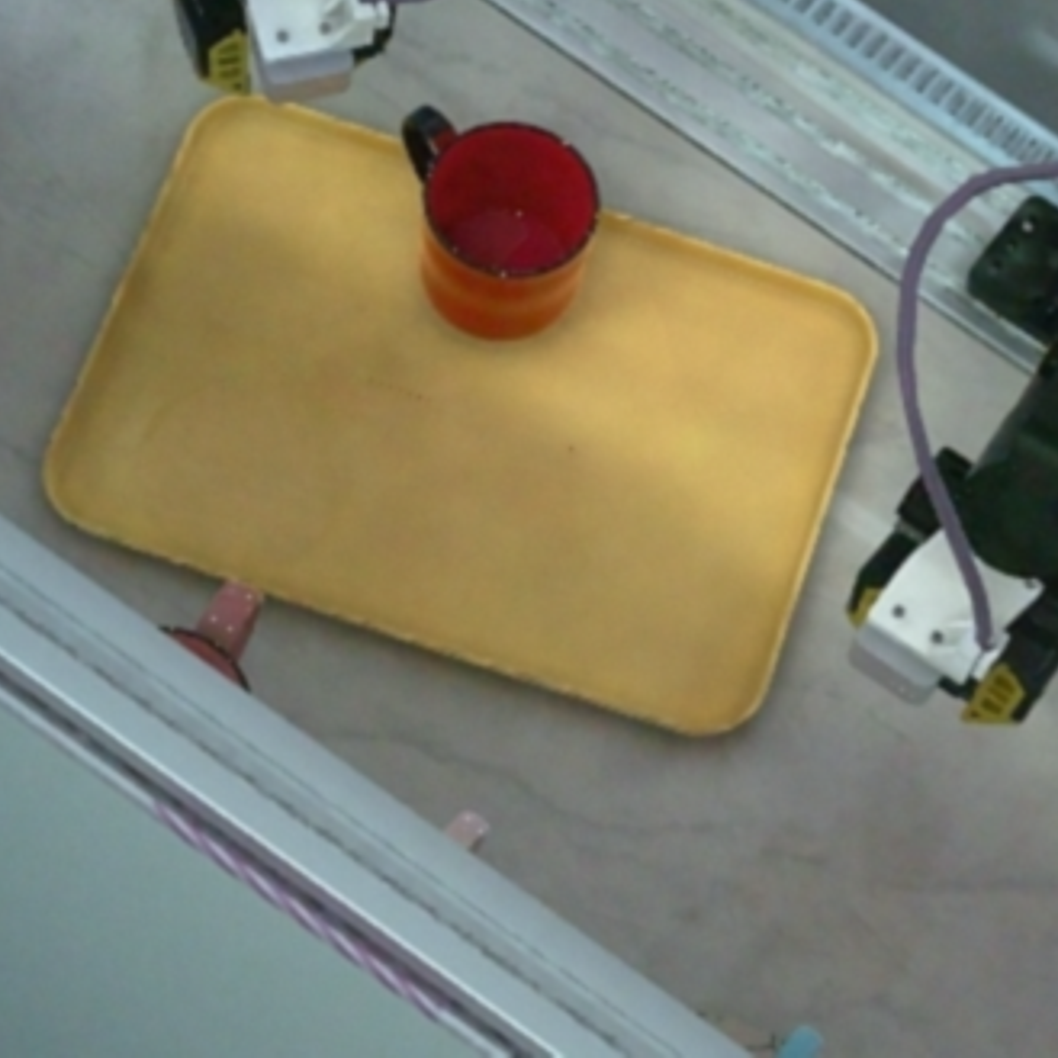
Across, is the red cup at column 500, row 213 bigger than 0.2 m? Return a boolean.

False

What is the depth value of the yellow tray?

Depth: 2.10 m.

